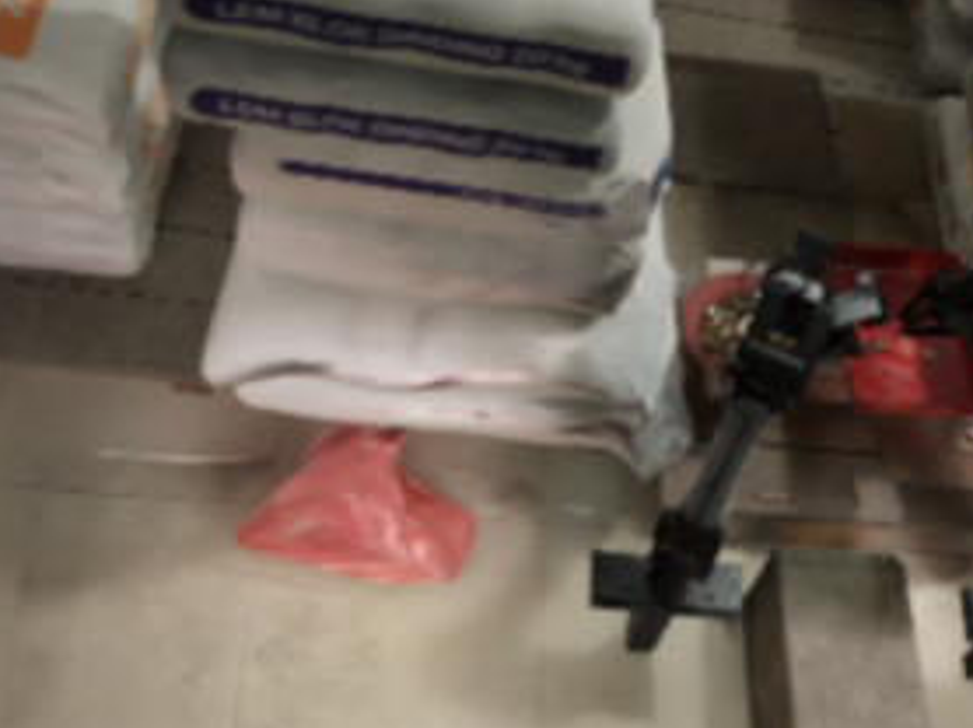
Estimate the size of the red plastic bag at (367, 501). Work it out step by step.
Physical span ~ 28.7 cm
Opposite edges: (283, 480), (475, 528)
Apparent span = sqrt((475 - 283)**2 + (528 - 480)**2) = 198 px
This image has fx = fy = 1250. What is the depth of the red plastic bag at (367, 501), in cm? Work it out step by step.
Depth = focal length * physical span / apparent span = 1250 * 28.7 / 198 = 181.2 cm
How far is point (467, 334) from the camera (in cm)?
170.9
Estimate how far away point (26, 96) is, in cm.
161.7
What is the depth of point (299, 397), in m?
1.780
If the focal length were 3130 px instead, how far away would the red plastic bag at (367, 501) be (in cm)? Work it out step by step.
Depth = focal length * physical span / apparent span = 3130 * 28.7 / 198 = 453.7 cm
